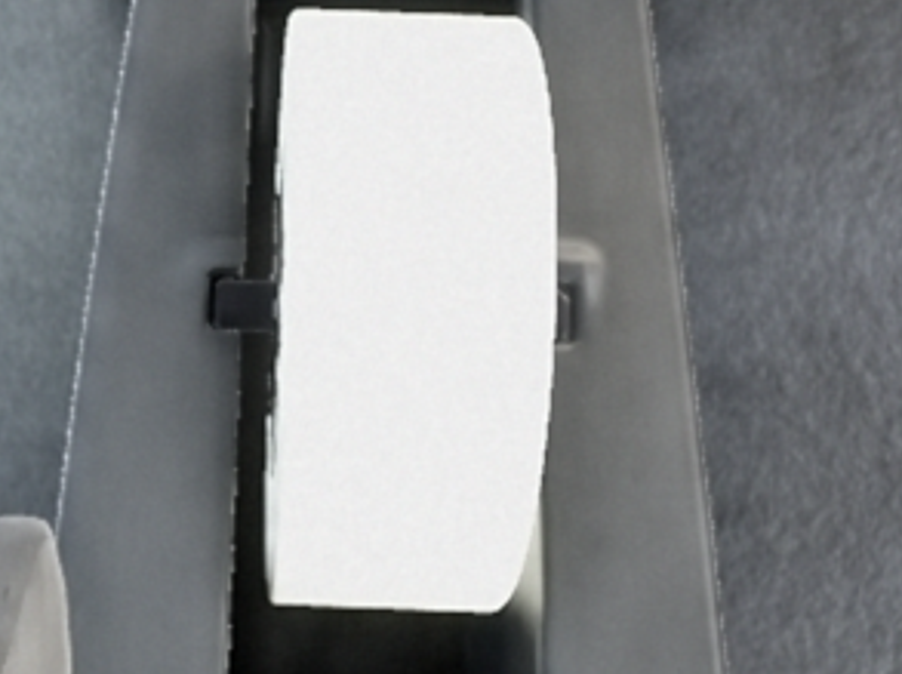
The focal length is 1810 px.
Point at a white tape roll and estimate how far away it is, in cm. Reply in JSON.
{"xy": [426, 475], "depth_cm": 13.3}
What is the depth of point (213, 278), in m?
0.156
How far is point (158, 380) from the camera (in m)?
0.151
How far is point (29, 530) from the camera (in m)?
0.101
